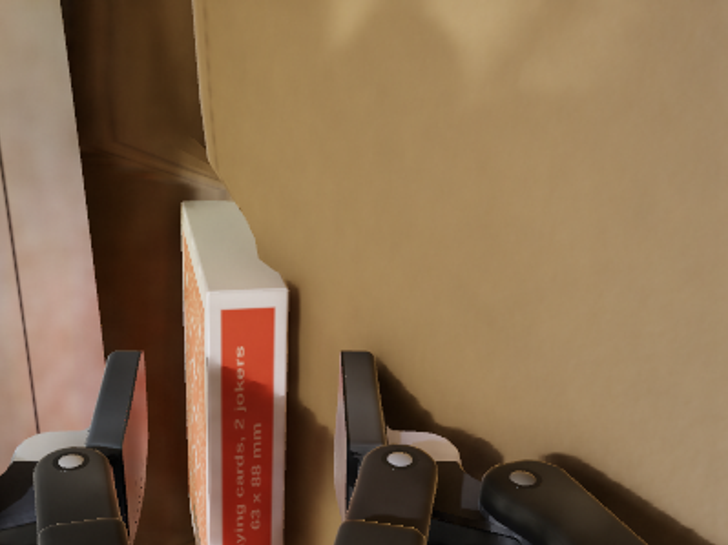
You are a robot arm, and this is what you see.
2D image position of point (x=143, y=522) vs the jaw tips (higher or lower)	lower
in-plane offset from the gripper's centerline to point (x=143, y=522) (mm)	32 left, 83 down
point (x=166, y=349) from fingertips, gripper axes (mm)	23 left, 28 down, 73 forward
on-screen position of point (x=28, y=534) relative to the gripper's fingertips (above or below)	below
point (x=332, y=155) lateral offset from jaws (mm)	18 right
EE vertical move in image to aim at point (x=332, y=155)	up
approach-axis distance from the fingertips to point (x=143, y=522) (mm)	67
